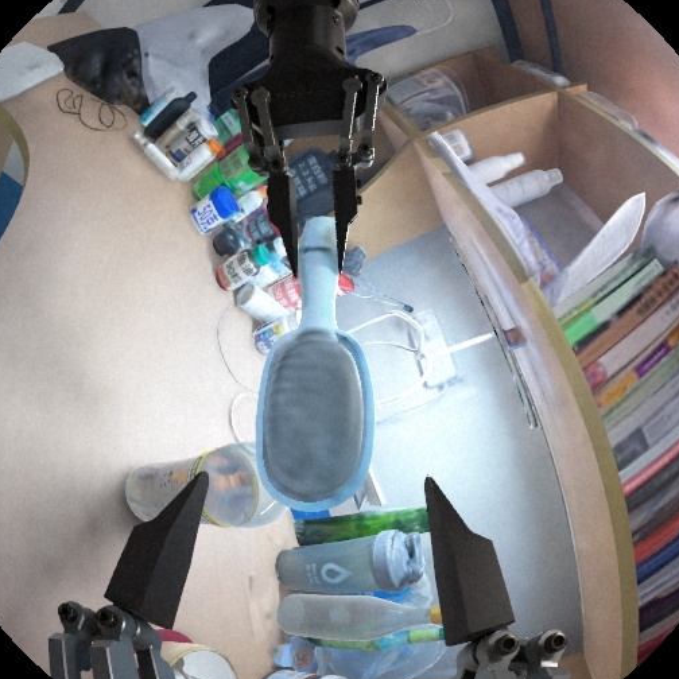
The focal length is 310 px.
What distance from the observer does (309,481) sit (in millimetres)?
107

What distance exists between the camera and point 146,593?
0.047 metres

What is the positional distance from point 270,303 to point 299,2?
528 mm

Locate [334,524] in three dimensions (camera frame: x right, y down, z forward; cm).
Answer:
(-0.8, 30.8, 44.4)

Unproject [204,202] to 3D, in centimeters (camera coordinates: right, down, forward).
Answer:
(-26.5, -26.8, 51.8)

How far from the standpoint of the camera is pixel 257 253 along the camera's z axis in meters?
0.518

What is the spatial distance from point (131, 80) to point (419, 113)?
24.38 inches

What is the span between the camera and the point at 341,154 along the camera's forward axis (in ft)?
0.467

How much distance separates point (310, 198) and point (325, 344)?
0.717 metres

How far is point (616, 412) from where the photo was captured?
235 millimetres

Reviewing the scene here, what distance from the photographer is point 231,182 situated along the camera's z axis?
535mm

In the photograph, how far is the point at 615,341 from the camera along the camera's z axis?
24.9cm

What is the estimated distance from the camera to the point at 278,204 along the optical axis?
0.508 ft

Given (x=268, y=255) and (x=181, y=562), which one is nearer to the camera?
(x=181, y=562)

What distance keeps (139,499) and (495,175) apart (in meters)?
0.680

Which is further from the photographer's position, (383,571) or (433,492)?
(383,571)

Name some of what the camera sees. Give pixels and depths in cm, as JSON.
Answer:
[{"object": "clear glass bottle", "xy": [353, 612], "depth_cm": 29.1}, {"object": "black bottle", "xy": [160, 124], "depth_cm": 44.2}, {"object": "light blue hairbrush", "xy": [297, 437], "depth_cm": 11.4}, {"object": "black cloth", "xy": [117, 80], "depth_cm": 33.7}, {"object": "white paper", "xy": [578, 271], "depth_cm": 28.9}]

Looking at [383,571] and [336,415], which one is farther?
[383,571]
